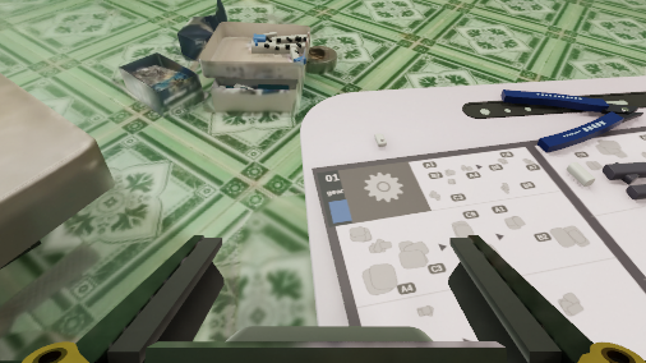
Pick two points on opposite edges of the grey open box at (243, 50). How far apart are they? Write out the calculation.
Actual size ≈ 21.1 cm
Edge pixels: (202, 50), (308, 50)
Apparent size = 308 - 202 = 106 px
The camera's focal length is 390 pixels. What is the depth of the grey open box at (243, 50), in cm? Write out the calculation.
Depth = focal length × actual size / apparent size = 390 × 21.1 / 106 = 77.6 cm
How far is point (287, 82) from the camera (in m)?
0.82
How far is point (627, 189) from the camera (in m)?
0.30
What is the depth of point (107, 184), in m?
0.41
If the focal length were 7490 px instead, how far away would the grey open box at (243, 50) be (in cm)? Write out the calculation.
Depth = focal length × actual size / apparent size = 7490 × 21.1 / 106 = 1490.9 cm
